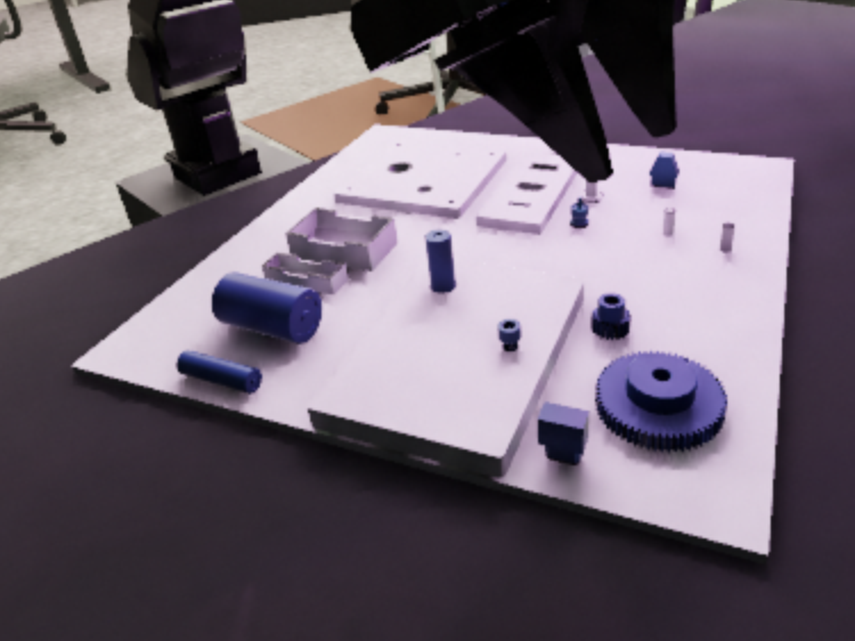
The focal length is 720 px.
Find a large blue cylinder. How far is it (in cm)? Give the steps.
Location: (286, 304)
Endpoints: (212, 292), (321, 321)
Apparent size = √((321 - 212)² + (321 - 292)²) = 113 px
Physical size ≈ 6.7 cm
Depth = focal length × physical size / apparent size = 720 × 6.7 / 113 = 42.7 cm
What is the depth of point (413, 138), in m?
0.682
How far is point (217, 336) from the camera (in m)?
0.440
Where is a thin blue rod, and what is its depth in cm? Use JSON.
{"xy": [222, 377], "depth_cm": 39.0}
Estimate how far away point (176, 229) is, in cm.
57.8
